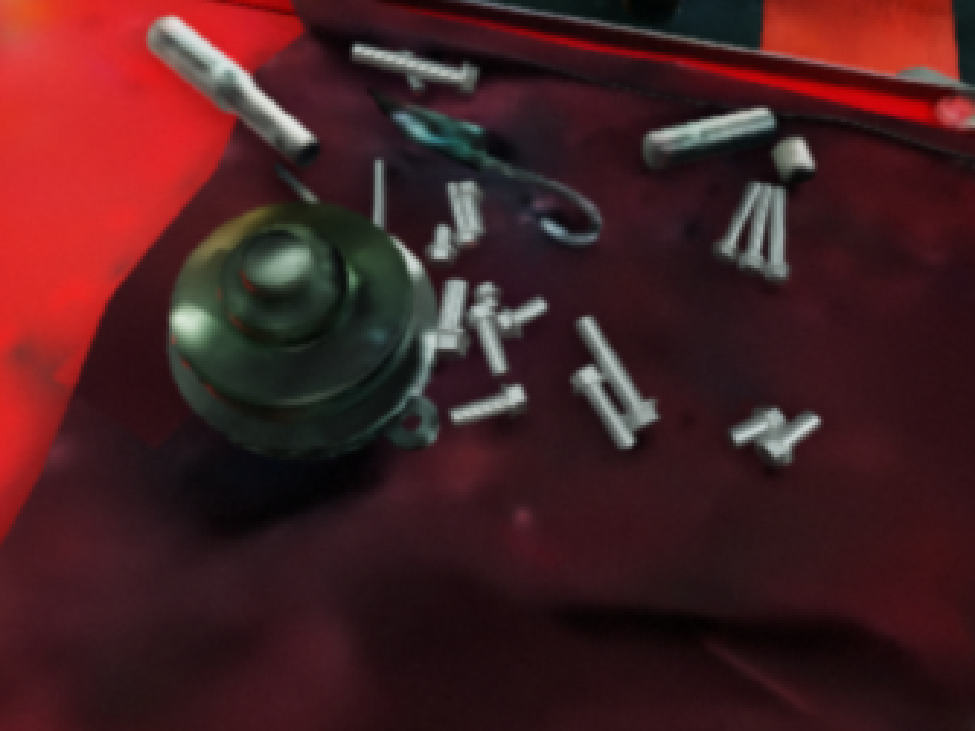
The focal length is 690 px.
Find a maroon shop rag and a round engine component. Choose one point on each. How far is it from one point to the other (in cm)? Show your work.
Maroon shop rag: pixel (755, 703), depth ~ 16.7 cm
Round engine component: pixel (292, 295), depth ~ 15.0 cm
Offset across the image ~ 14.6 cm
Depth offset = 16.7 - 15.0 = 1.7 cm
Distance = sqrt(offset across the image**2 + depth offset**2) = sqrt(14.6**2 + 1.7**2) = 14.7 cm
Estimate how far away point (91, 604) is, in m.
0.182
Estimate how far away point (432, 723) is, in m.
0.166
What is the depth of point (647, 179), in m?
0.257
